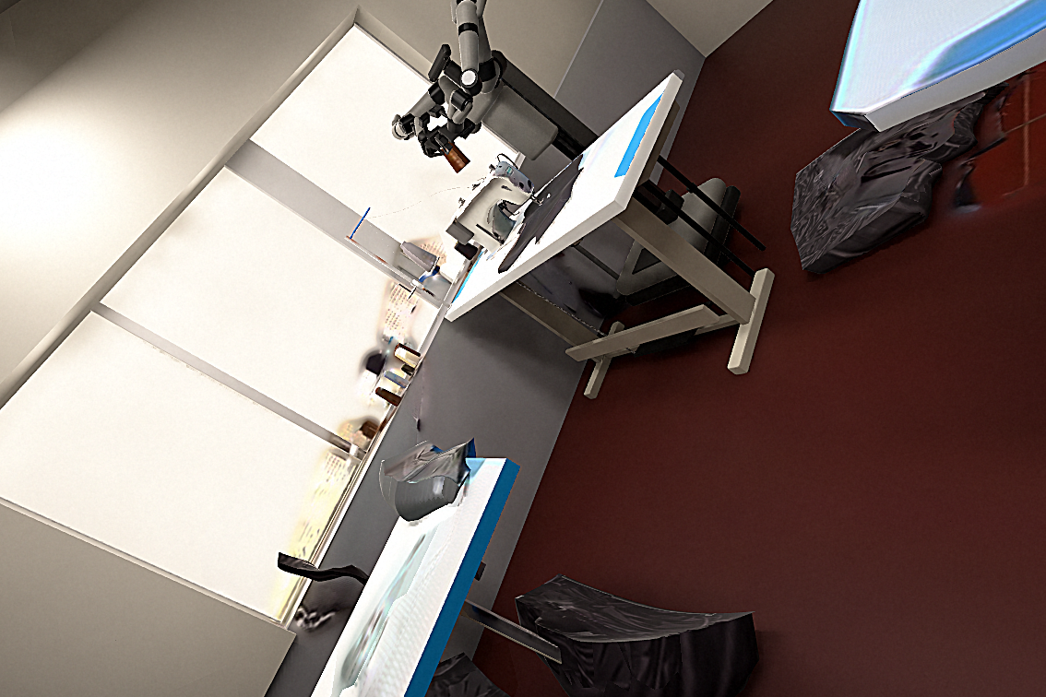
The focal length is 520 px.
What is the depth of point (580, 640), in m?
1.149
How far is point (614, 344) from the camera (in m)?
2.167
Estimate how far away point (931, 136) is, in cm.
150.3
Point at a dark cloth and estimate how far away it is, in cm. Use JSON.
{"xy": [535, 218], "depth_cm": 189.7}
